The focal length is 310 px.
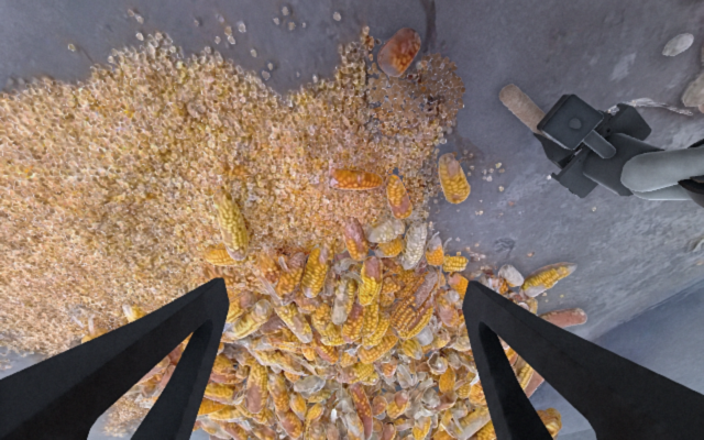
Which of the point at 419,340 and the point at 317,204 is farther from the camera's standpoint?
the point at 419,340

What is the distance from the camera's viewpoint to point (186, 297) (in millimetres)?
93

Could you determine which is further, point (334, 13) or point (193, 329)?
point (334, 13)

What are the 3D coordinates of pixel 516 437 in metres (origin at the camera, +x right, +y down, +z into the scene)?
(0.046, 0.061, 0.087)

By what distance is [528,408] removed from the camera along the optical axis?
9.2 cm

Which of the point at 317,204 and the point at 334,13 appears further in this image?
the point at 317,204

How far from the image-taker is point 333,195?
46.9cm

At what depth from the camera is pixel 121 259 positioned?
0.476 meters

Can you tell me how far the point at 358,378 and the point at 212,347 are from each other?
1.911ft

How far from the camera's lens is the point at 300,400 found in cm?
63.2

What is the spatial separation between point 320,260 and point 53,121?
0.393 meters

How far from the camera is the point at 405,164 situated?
1.539ft

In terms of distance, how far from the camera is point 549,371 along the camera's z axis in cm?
7.1

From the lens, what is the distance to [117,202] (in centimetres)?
42.9

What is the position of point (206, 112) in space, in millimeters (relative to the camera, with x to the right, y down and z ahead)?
(-188, -138, 403)

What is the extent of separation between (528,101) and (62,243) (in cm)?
70.0

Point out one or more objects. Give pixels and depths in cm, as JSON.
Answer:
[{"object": "yellow corn ear", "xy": [455, 191], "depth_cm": 46.1}, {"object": "orange corn ear", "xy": [349, 176], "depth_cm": 44.5}]

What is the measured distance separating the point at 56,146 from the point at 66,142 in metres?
0.012
